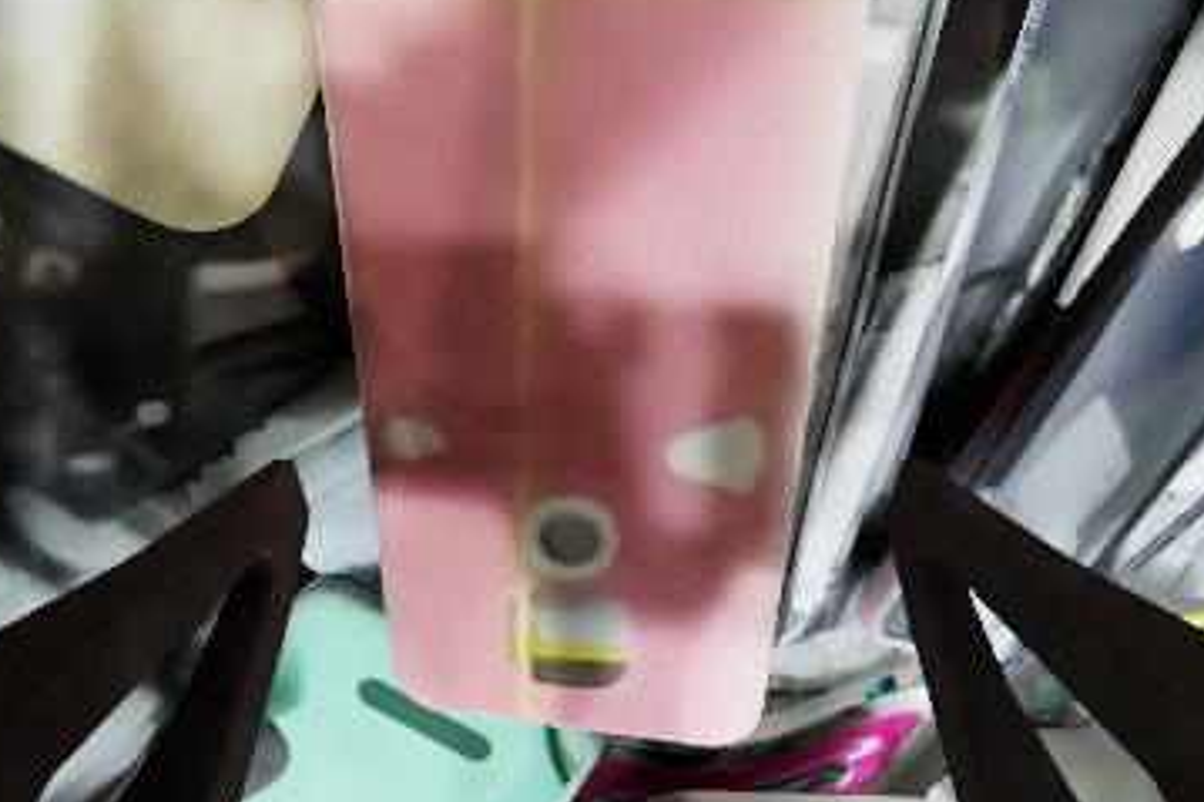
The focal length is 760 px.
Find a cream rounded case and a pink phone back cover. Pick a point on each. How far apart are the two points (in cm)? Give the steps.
Cream rounded case: at (192, 132), depth ≈ 11.9 cm
Pink phone back cover: at (581, 65), depth ≈ 10.7 cm
Offset in the image plane ≈ 6.1 cm
Depth offset = 11.9 − 10.7 = 1.2 cm
Straight-line distance = √(offset in the image plane² + depth offset²) = √(6.1² + 1.2²) = 6.2 cm
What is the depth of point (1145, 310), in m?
0.163
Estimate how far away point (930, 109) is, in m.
0.132
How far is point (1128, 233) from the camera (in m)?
0.152
